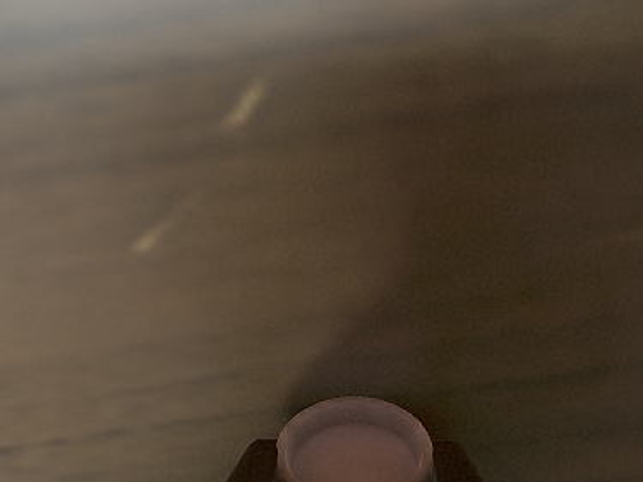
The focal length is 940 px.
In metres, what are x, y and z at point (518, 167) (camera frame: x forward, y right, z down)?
(0.092, 0.019, -0.007)

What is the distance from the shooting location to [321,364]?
0.348 ft

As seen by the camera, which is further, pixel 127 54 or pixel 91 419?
pixel 91 419

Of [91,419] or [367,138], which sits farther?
[91,419]

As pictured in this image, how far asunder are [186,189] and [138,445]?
3.6 cm

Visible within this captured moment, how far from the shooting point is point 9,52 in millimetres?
88

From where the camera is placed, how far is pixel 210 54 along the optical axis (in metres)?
0.087

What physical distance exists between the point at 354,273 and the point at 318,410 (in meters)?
0.017

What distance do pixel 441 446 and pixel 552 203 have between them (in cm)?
2.9

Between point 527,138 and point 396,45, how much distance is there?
16 millimetres

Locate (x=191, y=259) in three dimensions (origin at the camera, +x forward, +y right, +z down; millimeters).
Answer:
(99, -14, 2)

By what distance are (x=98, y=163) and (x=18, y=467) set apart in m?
0.045

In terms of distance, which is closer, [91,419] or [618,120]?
[618,120]

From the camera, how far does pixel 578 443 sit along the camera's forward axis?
0.365 feet

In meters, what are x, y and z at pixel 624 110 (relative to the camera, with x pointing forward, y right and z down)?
(0.089, 0.029, -0.012)

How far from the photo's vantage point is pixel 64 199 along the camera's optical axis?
0.096 meters

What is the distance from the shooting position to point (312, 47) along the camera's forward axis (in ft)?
0.284

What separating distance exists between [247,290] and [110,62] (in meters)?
0.028

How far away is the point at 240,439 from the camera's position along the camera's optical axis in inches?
4.43

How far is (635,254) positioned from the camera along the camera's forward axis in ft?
0.318

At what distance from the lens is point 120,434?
0.113 meters
